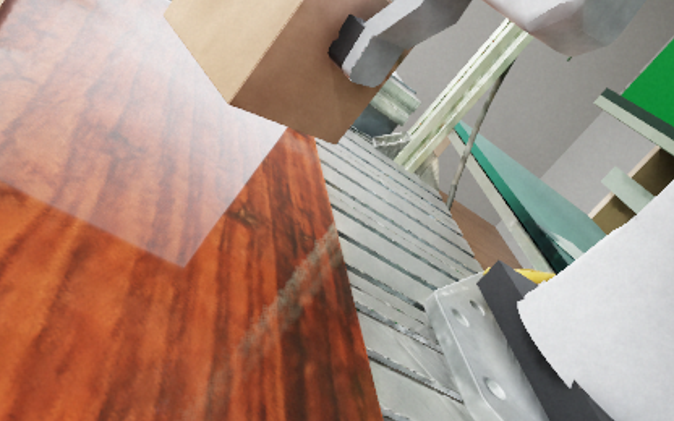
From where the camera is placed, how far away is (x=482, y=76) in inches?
26.35

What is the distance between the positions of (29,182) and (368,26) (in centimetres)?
15.9

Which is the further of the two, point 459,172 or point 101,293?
point 459,172

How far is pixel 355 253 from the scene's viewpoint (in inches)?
16.36

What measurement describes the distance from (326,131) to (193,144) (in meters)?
0.17

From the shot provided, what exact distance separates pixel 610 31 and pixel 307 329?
7.93 inches

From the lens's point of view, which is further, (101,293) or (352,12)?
(101,293)

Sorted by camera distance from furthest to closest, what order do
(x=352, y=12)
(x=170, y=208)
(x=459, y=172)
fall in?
(x=459, y=172) > (x=170, y=208) > (x=352, y=12)

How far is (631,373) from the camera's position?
33.2cm

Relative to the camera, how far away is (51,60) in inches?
13.67

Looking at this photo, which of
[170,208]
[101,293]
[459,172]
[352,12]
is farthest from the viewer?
[459,172]

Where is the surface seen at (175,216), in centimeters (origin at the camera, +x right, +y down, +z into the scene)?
(-8.1, 0.3, 30.4)

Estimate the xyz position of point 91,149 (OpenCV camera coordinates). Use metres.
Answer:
(-0.123, -0.031, 0.302)

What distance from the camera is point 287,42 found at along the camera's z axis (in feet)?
0.63

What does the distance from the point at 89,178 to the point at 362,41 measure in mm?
158

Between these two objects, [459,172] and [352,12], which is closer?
[352,12]

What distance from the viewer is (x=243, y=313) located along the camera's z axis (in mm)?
277

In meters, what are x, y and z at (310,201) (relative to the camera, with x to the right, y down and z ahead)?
(-0.019, -0.007, 0.433)

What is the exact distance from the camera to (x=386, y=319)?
370 mm

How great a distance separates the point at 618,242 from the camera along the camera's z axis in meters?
0.37

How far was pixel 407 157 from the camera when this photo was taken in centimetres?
70.0

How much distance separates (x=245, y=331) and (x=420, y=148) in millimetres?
476

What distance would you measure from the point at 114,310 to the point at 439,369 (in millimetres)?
205
